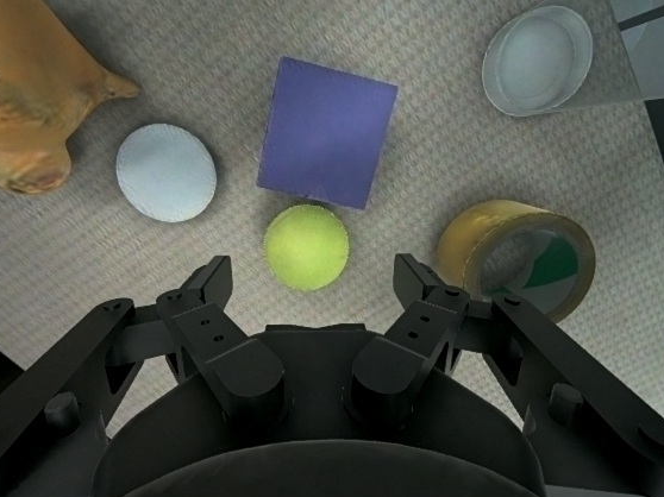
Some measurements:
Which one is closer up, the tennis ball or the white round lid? tennis ball
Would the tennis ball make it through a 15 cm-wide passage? yep
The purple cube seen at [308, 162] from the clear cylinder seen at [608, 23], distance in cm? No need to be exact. 15
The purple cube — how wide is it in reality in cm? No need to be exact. 7
